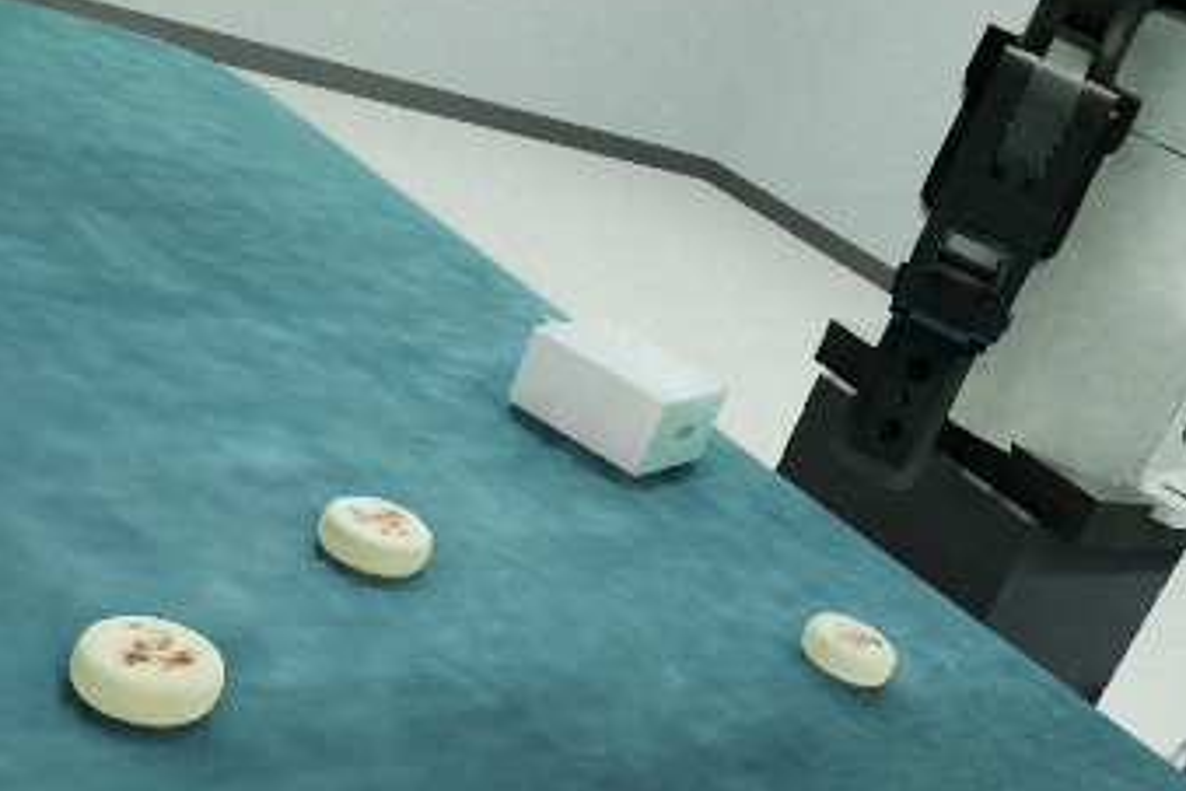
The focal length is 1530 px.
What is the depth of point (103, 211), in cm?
50.7
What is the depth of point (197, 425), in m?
0.395
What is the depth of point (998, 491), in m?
0.659
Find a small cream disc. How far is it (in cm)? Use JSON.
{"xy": [183, 684], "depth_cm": 27.8}
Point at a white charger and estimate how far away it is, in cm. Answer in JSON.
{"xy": [641, 407], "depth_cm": 48.2}
